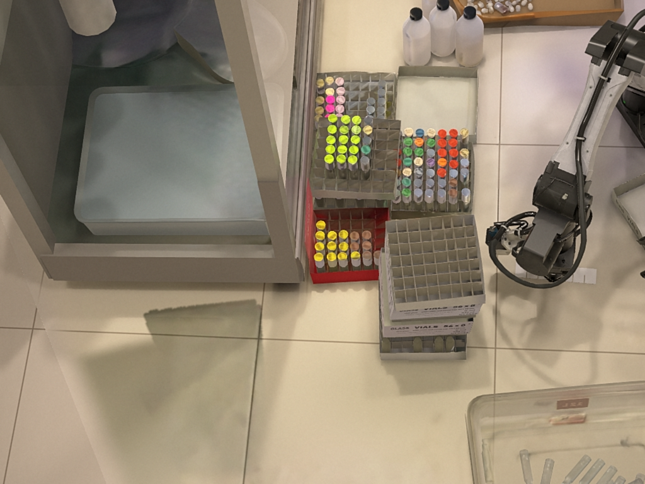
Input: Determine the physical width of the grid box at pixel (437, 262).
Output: Roughly 0.15 m
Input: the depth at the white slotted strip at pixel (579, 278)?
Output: Roughly 2.39 m
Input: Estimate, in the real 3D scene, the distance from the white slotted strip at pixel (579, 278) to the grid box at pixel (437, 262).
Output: Roughly 0.31 m
